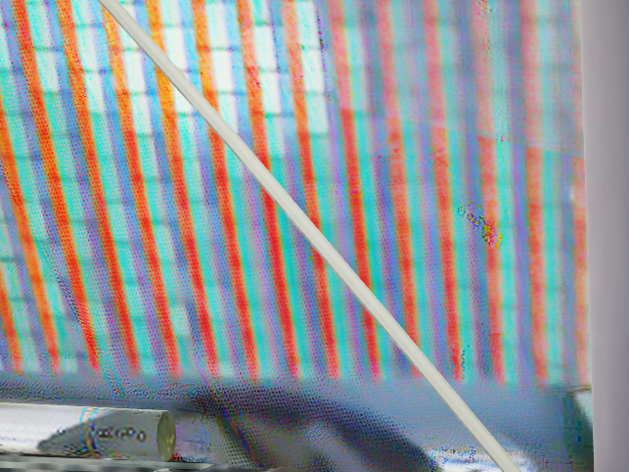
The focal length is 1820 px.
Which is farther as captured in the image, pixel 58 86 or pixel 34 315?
pixel 34 315

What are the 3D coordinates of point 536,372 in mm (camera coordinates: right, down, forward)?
(204, 125, 1672)

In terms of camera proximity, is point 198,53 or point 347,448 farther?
point 347,448

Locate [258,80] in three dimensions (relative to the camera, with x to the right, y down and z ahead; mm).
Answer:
(-48, -133, 1556)

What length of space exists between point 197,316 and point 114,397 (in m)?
0.14

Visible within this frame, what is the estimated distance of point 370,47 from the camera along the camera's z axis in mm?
1517

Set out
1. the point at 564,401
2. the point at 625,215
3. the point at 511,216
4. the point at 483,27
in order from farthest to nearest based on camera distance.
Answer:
the point at 564,401 > the point at 511,216 > the point at 483,27 > the point at 625,215

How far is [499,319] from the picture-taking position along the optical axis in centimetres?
164.8

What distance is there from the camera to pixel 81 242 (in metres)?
1.69

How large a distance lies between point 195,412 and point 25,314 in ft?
0.63

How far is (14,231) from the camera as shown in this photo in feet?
5.59

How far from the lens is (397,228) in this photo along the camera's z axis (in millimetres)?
1614

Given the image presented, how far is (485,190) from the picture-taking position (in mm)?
1574

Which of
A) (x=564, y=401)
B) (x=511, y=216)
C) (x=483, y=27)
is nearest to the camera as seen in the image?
(x=483, y=27)

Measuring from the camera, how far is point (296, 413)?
176.3 centimetres

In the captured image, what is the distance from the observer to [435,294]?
164.6cm

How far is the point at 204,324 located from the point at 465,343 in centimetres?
24.7

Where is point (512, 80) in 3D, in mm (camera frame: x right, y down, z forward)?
(164, -128, 1509)

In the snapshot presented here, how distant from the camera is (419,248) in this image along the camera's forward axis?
63.83 inches

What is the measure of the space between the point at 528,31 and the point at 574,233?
199mm

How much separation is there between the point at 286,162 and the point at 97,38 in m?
0.20
